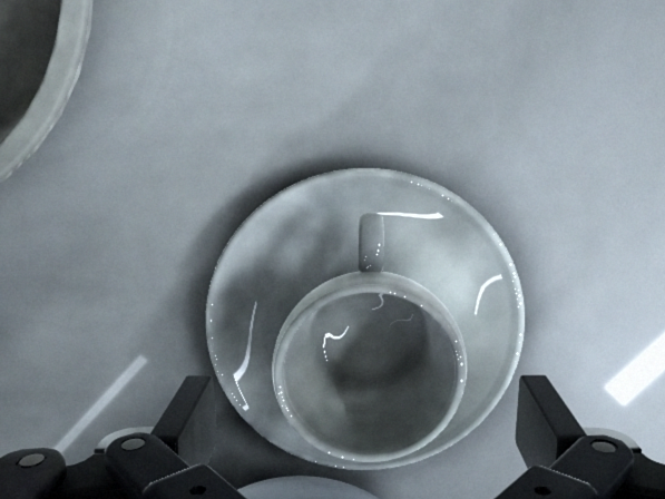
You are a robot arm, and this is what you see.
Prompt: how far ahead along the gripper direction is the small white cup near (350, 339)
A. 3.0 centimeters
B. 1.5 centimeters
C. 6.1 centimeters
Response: C

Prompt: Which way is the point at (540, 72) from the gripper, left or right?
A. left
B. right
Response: B

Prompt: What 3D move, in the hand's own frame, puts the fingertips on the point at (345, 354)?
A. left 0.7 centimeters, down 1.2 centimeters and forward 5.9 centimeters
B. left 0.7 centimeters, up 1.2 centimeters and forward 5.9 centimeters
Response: A

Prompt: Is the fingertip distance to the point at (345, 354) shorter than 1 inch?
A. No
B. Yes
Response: A

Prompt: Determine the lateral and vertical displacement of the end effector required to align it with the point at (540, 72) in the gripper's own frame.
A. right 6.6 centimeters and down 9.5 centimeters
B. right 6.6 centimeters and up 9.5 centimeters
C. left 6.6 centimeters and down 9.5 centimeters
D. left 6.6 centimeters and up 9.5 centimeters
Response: B

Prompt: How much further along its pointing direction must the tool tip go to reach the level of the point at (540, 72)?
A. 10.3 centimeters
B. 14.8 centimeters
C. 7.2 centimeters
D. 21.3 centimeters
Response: C

